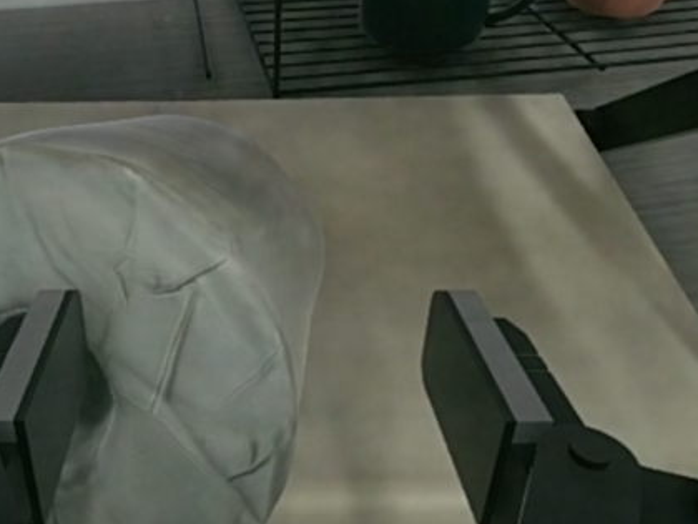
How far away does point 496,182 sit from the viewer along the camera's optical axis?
35.8cm

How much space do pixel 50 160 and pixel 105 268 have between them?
0.023 metres

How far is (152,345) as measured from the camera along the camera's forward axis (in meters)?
0.128

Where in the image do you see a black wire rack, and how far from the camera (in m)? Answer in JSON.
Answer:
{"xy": [276, 22], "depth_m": 0.385}

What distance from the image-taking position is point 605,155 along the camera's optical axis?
1.413 ft

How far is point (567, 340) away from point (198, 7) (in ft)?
1.262

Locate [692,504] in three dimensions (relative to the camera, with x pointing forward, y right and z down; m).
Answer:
(0.097, 0.042, 0.031)

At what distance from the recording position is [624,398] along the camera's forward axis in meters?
0.273

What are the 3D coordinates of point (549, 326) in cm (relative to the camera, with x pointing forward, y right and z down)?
(29.5, 7.6, 2.6)

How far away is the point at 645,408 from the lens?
27.1cm

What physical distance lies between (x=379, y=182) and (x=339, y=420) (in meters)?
0.140

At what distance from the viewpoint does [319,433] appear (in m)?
0.247

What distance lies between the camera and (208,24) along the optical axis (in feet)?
1.681

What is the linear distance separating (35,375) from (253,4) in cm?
47.1

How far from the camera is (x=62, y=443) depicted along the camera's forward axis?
110 millimetres
